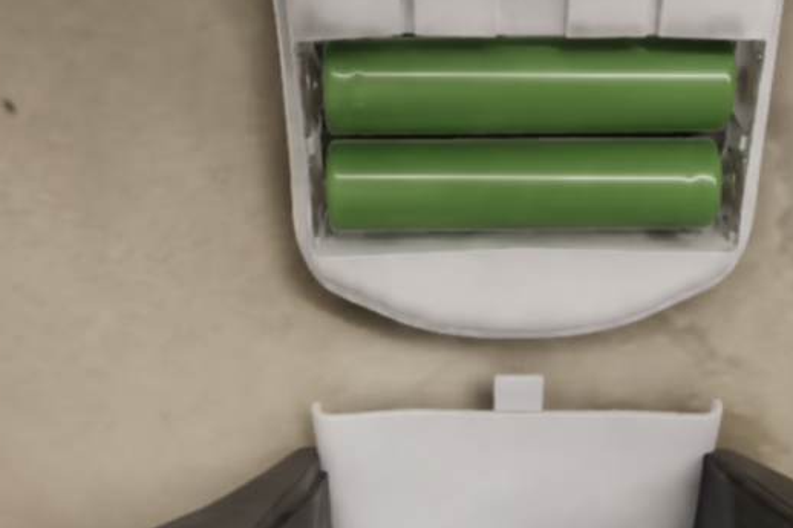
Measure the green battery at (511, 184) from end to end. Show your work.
Actual size ≈ 4.4 cm
Endpoints: (321, 186), (722, 183)
Size in the image = √((722 − 321)² + (186 − 183)²) = 401 px
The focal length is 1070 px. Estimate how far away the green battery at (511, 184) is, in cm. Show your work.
Depth = focal length × actual size / size in the image = 1070 × 4.4 / 401 = 11.7 cm
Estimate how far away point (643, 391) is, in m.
0.145
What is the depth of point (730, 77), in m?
0.111
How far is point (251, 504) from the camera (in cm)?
10.8
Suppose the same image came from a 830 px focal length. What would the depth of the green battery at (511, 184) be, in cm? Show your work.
Depth = focal length × actual size / size in the image = 830 × 4.4 / 401 = 9.1 cm
